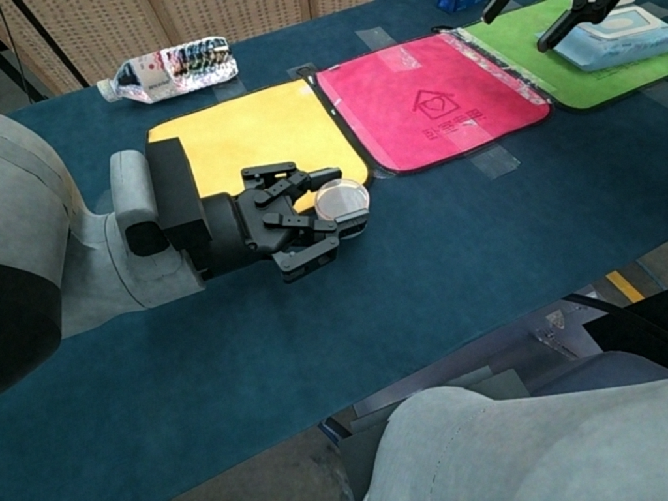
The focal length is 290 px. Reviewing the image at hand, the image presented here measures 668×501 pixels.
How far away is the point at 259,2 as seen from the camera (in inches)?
37.35

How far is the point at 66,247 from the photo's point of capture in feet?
0.667

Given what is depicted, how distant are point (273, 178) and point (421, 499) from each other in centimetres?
28.8

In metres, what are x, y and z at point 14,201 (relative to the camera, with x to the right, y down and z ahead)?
(-0.161, -0.024, 0.146)

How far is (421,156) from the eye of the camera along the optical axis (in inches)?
16.06

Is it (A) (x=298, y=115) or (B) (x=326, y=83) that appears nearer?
(A) (x=298, y=115)

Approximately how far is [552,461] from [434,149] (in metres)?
0.409

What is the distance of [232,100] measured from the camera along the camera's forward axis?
0.510 m

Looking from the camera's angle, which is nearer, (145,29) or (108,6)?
(108,6)

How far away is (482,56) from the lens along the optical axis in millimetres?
515

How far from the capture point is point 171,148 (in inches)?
8.81

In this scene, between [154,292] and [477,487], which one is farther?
[154,292]

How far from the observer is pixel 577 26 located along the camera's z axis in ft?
1.569

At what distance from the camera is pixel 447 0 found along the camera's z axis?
1.975 feet

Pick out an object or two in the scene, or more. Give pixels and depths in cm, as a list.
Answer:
- pink cloth (377,108): 46.8 cm
- clear water bottle (166,75): 48.5 cm

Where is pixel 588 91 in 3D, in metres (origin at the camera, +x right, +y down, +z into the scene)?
(0.392, -0.245, 0.448)

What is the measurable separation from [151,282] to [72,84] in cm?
126.8

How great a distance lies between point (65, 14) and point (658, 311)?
5.224ft
